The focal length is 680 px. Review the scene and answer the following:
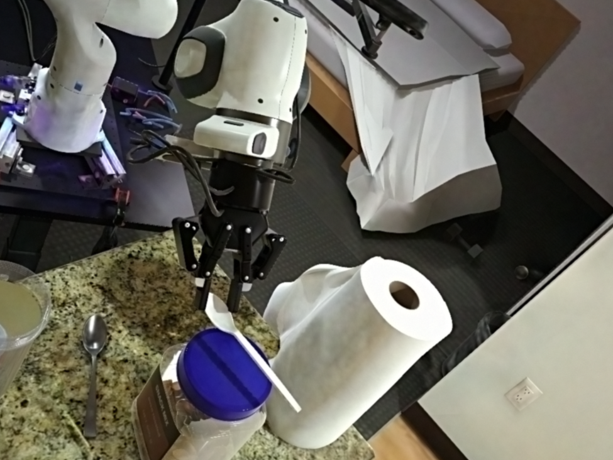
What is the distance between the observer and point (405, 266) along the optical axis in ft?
3.005

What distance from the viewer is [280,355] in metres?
1.000

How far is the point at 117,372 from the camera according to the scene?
92.6cm

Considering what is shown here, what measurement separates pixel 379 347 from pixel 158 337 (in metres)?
0.344

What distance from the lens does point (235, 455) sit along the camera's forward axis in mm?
928

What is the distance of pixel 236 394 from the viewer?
0.780m

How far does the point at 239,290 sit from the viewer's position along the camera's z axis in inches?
31.38

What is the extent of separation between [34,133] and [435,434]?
173.3 cm

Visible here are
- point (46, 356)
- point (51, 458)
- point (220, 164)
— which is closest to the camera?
point (220, 164)

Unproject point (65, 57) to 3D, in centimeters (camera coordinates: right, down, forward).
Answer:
(-44.9, -32.1, 127.8)

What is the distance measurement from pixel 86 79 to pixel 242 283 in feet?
2.313

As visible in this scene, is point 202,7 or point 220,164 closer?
point 220,164

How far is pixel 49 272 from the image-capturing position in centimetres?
98.4

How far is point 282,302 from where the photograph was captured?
1107 mm

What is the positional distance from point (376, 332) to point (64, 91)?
83.3 cm

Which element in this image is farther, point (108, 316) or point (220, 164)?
point (108, 316)

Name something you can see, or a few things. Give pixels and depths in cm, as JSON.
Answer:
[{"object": "white plastic spoon", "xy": [222, 317], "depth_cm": 80.5}, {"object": "small black box", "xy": [119, 88], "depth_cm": 169.2}, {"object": "metal spoon", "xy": [97, 333], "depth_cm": 94.4}]

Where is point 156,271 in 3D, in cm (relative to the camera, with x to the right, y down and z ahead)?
(-23.7, 6.6, 108.1)
